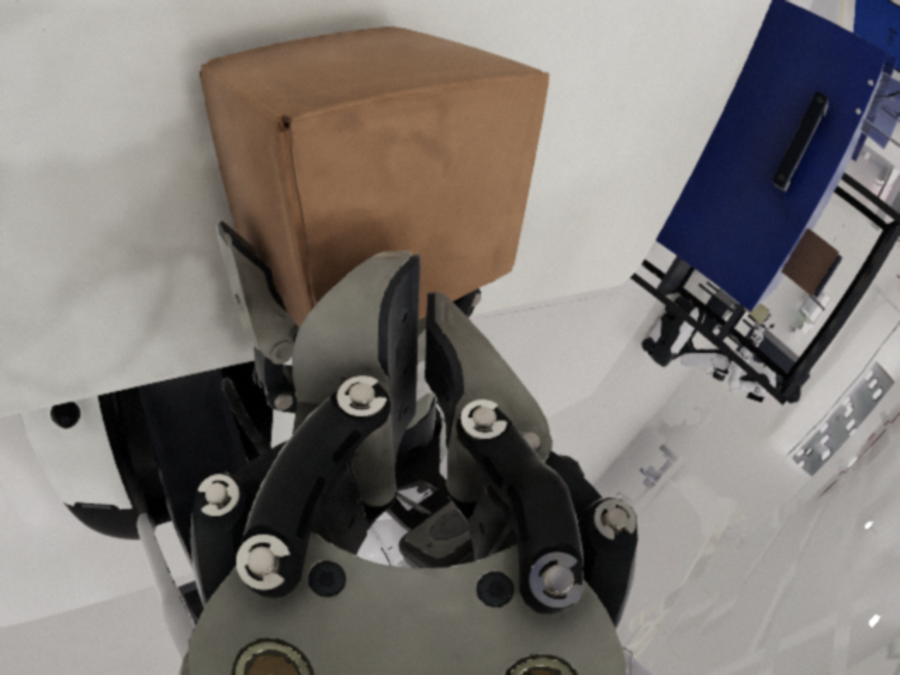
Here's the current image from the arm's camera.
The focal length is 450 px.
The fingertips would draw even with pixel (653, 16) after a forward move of 9.3 in.
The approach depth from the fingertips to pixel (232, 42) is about 2.3 in.
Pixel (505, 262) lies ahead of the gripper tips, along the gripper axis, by 1.3 in.
